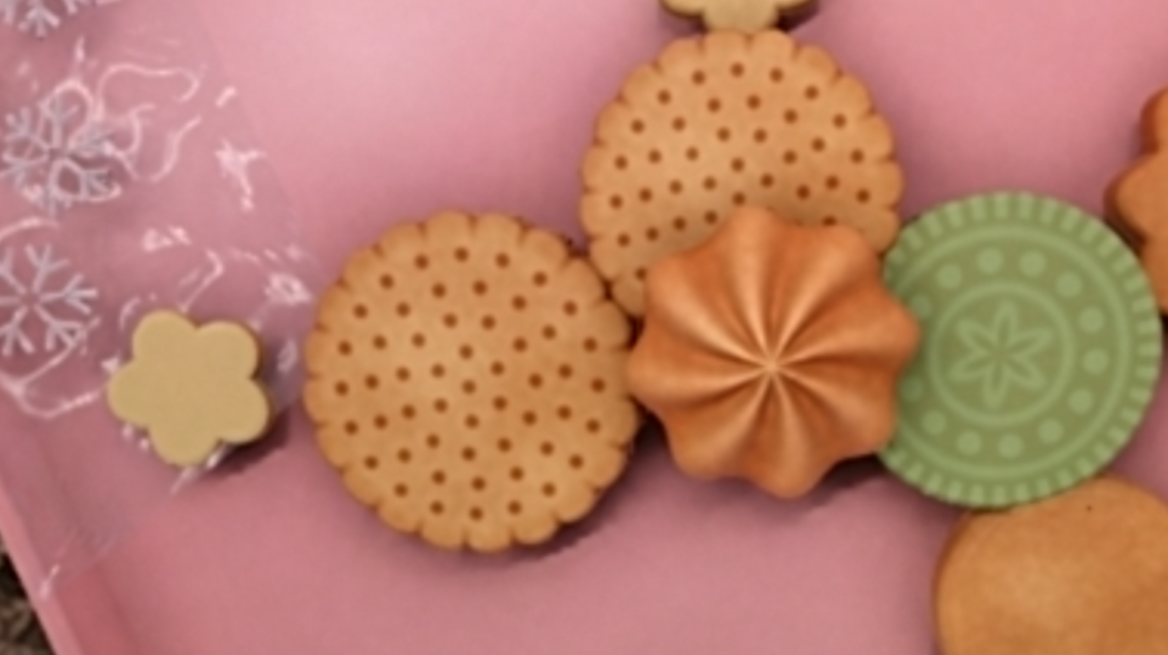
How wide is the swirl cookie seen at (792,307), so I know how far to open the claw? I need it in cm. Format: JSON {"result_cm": 3.2}
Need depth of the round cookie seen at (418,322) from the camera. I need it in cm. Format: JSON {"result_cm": 14.9}
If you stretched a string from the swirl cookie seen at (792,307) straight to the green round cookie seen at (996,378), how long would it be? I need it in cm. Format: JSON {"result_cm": 3.1}
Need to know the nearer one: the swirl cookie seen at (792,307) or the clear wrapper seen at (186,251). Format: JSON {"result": "swirl cookie"}
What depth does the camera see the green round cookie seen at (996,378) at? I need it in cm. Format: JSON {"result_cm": 14.5}
